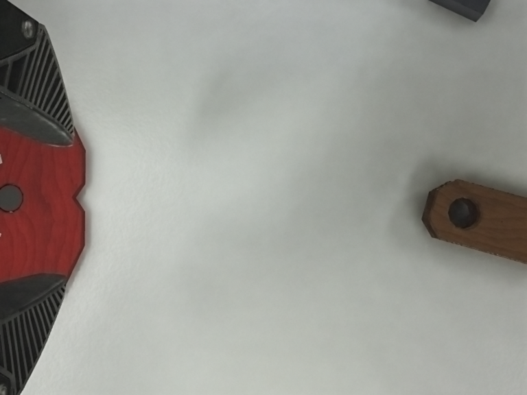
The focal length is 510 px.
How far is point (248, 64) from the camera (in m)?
0.254
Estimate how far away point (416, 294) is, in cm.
24.4
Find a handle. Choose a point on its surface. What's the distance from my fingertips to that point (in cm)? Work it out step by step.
Where the fingertips would meet: pixel (62, 209), depth: about 19.9 cm
Handle: pixel (484, 230), depth: about 22.7 cm
Forward = object depth - fingertip depth = 22.7 - 19.9 = 2.8 cm
Right of the fingertips: about 17.7 cm
Down from the fingertips: about 1.0 cm
Total distance = sqrt(forward^2 + right^2 + down^2) = sqrt(2.8^2 + 17.7^2 + 1.0^2) = 17.9 cm
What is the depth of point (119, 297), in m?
0.253
